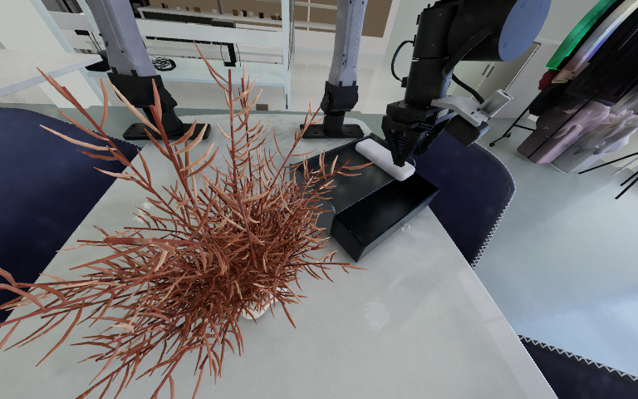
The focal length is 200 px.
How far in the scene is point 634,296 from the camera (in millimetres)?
1132

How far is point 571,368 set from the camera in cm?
30.5

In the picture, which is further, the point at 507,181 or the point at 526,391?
the point at 507,181

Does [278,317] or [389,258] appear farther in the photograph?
[389,258]

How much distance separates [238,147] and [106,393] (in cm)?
48.1

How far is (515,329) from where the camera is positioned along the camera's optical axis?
95.7 centimetres

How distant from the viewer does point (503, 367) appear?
26.9 centimetres

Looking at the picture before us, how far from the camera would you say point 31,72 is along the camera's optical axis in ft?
2.224

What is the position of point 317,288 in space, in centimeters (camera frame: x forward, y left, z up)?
(31.4, 0.2, -14.3)

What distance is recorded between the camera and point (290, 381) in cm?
24.0

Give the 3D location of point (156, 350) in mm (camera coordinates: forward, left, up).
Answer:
(247, 204, -190)

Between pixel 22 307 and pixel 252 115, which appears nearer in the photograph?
pixel 22 307

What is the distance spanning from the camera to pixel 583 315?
1032 mm

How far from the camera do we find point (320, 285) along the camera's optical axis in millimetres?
318

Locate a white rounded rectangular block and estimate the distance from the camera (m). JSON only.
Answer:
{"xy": [382, 158], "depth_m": 0.415}

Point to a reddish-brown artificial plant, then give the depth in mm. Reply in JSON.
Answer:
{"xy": [249, 252], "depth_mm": 187}

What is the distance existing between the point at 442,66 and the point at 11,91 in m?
1.185

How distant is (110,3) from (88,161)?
1.288ft

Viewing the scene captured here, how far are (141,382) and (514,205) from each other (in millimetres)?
2211
